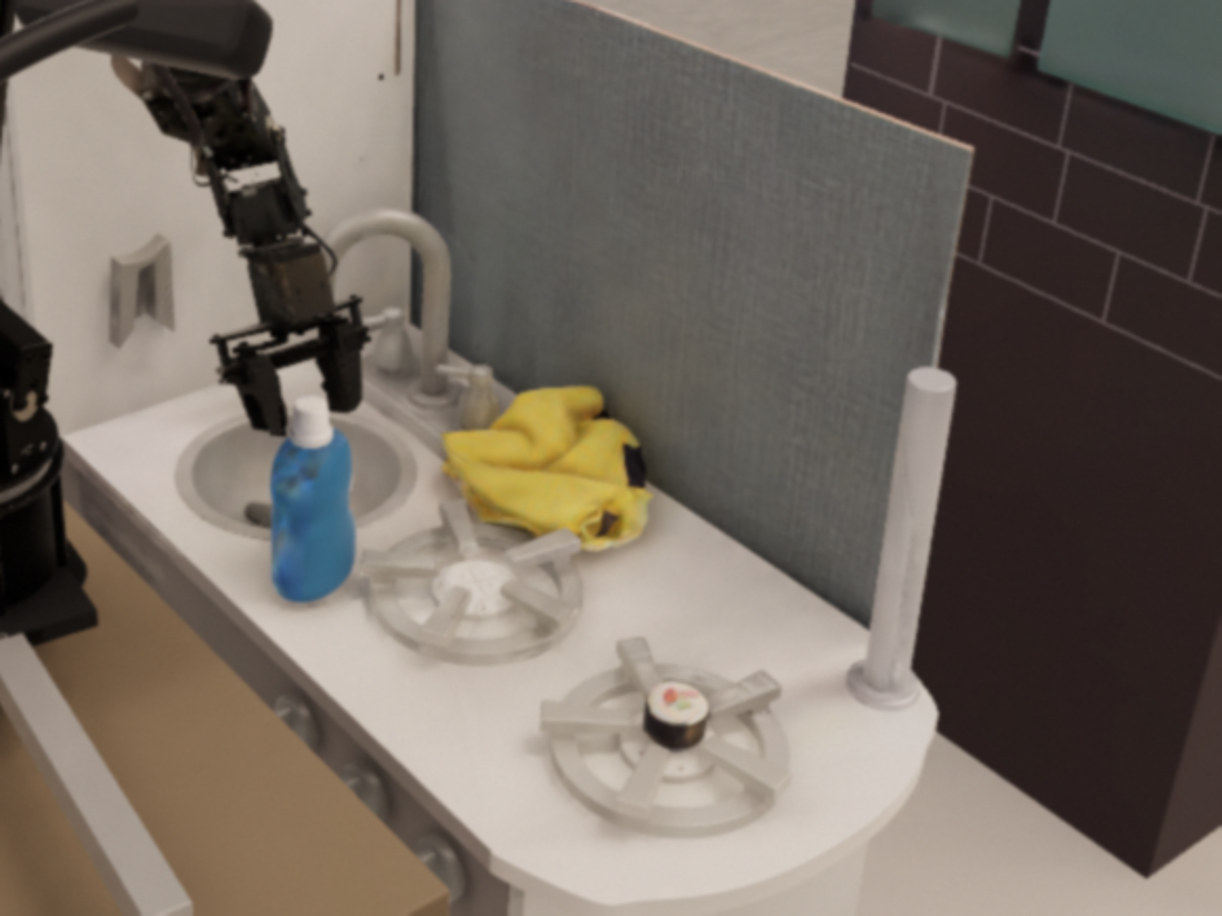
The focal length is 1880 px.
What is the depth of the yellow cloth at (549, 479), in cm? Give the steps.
Physical span ≈ 12.0 cm
Edge pixels: (478, 517), (634, 436)
Span in the image = √((634 − 478)² + (517 − 436)²) = 176 px
Distance = focal length × physical span ÷ span in the image = 1880 × 12.0 ÷ 176 = 128.2 cm
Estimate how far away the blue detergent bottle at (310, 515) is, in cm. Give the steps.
Physical span ≈ 5.1 cm
Edge pixels: (270, 515), (352, 515)
Span in the image = 352 − 270 = 82 px
Distance = focal length × physical span ÷ span in the image = 1880 × 5.1 ÷ 82 = 116.9 cm
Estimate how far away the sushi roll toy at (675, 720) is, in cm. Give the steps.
Physical span ≈ 3.7 cm
Edge pixels: (675, 683), (675, 751)
Span in the image = 751 − 683 = 68 px
Distance = focal length × physical span ÷ span in the image = 1880 × 3.7 ÷ 68 = 102.3 cm
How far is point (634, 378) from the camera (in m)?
1.244
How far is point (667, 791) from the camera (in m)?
0.999
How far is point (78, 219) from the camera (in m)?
1.234
